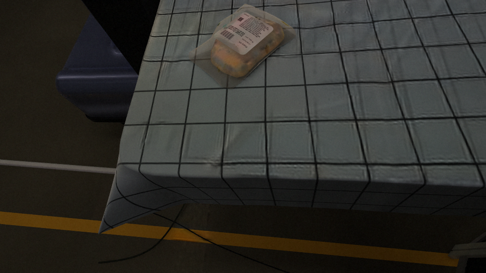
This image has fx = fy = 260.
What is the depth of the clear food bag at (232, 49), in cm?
40.0
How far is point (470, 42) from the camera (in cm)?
35.9
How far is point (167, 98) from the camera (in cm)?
38.4
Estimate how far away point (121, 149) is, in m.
0.35
